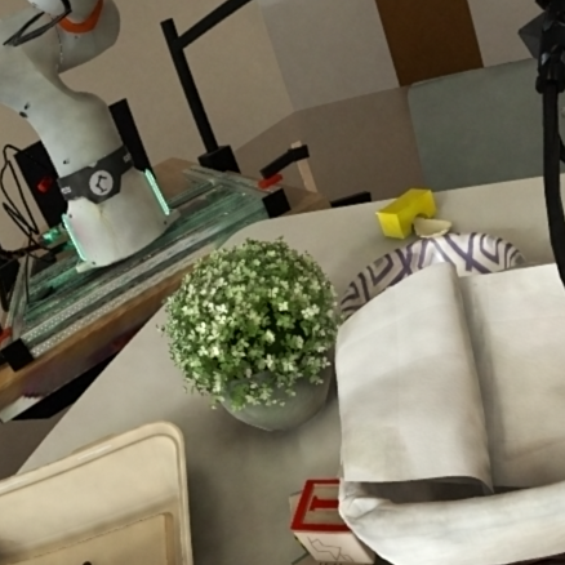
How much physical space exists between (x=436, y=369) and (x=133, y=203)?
0.637 m

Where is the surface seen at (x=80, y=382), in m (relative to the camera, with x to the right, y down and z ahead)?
(-0.301, 0.146, 0.750)

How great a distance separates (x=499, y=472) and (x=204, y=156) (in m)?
1.173

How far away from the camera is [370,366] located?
0.246 m

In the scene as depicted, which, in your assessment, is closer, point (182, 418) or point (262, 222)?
point (182, 418)

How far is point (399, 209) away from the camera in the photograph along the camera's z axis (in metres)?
0.557

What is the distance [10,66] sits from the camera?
0.619 m

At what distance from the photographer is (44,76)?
650 mm

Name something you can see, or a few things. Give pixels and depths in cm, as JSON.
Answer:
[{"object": "takeout clamshell box", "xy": [107, 506], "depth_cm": 36.1}, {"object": "folded white cloth", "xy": [382, 405], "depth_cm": 21.4}, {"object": "potted plant", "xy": [267, 329], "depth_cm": 31.6}]

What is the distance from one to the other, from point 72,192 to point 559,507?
2.397ft

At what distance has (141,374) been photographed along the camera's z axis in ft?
1.747

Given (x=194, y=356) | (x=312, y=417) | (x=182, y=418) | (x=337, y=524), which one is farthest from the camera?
(x=182, y=418)

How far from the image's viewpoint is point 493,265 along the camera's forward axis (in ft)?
1.350

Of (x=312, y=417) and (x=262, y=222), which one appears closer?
(x=312, y=417)

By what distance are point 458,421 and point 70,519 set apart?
0.313 meters

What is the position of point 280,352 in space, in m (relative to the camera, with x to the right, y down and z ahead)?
(-0.002, 0.043, 0.334)

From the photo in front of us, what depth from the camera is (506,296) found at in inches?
10.14

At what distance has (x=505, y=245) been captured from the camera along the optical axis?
1.303 ft
